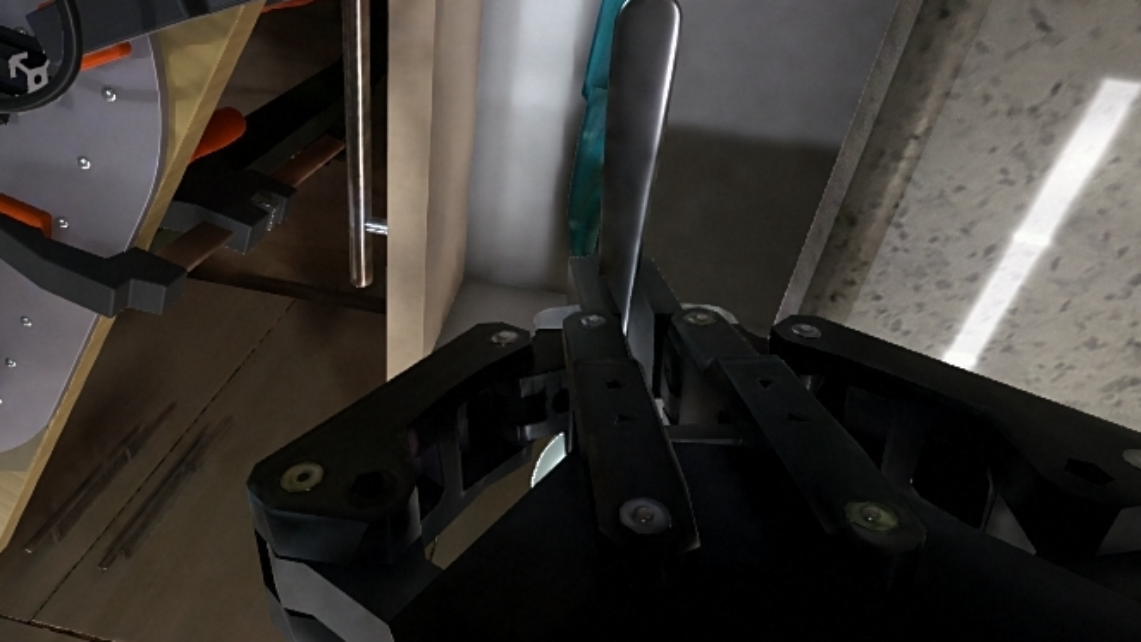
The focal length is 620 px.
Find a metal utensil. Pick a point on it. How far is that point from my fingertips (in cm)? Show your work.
Where the fingertips would meet: pixel (607, 288), depth ≈ 17.2 cm
Metal utensil: pixel (632, 83), depth ≈ 12.7 cm
Forward = object depth − fingertip depth = 12.7 − 17.2 = -4.5 cm
Right of the fingertips ≈ -0.3 cm
Down from the fingertips ≈ -4.6 cm
Straight-line distance = √(forward² + right² + down²) = √((-4.5)² + (-0.3)² + (-4.6)²) = 6.4 cm
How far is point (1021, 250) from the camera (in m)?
0.19
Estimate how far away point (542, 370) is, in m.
0.12
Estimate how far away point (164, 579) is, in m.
0.74
